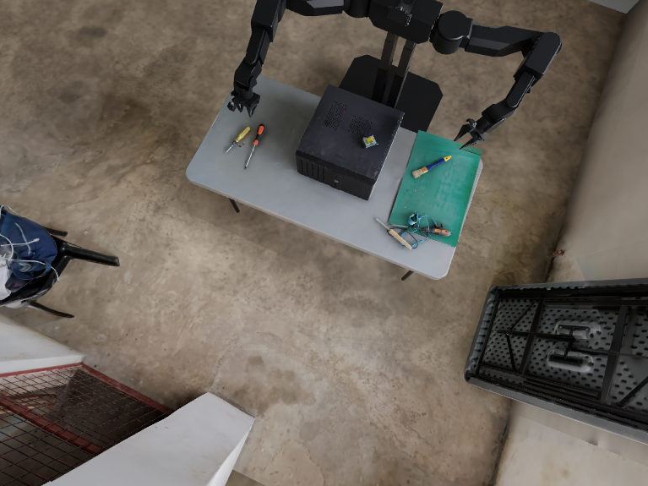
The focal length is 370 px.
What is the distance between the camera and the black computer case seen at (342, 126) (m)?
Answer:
1.53 meters
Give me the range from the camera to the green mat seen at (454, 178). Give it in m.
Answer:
1.67 meters
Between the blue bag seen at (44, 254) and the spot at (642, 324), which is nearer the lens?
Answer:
The spot at (642, 324)
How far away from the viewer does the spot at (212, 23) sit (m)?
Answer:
2.69 meters
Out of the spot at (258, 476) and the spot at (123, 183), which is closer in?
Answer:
The spot at (258, 476)
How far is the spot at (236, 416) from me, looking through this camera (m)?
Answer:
1.93 meters
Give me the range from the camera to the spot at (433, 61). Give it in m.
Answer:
2.66 meters
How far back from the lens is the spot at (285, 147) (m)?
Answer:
1.70 meters
